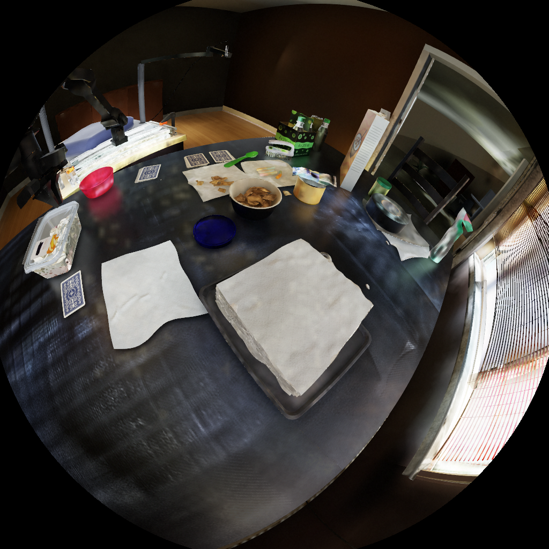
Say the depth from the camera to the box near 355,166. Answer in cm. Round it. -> Approx. 54 centimeters
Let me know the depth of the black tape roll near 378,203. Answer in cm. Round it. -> Approx. 54 centimeters
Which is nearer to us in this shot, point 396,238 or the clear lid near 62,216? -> The clear lid near 62,216
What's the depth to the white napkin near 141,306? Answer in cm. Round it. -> Approx. 28 centimeters
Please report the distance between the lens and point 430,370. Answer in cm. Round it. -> Approx. 82 centimeters
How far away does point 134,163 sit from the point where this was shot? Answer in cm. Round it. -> Approx. 56 centimeters
